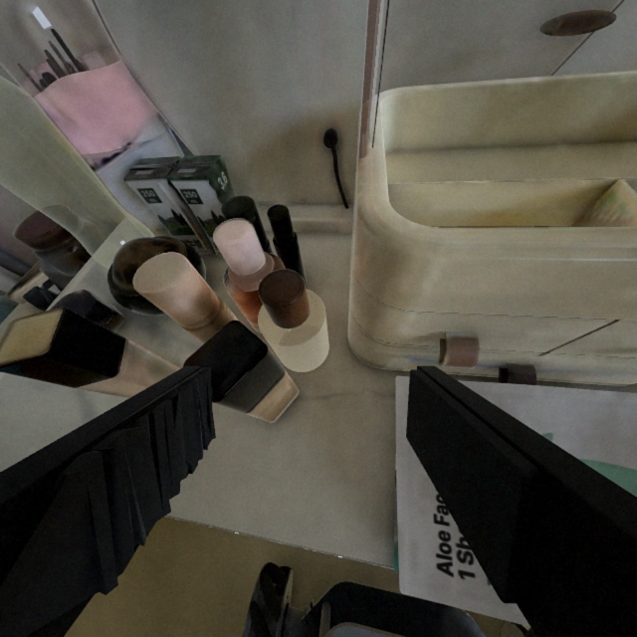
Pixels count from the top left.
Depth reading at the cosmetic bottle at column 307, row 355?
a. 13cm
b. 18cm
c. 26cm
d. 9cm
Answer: b. 18cm
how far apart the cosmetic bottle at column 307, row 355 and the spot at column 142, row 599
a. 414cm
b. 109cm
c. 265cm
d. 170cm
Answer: b. 109cm
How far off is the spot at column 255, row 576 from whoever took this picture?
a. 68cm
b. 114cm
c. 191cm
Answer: a. 68cm
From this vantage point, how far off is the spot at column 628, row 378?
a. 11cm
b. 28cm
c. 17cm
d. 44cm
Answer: c. 17cm
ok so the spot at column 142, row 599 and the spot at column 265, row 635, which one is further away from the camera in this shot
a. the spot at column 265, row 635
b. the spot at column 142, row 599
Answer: b. the spot at column 142, row 599
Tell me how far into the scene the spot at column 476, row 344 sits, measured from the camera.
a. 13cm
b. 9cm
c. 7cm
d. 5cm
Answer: a. 13cm
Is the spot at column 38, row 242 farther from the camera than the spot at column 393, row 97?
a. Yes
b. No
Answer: a. Yes
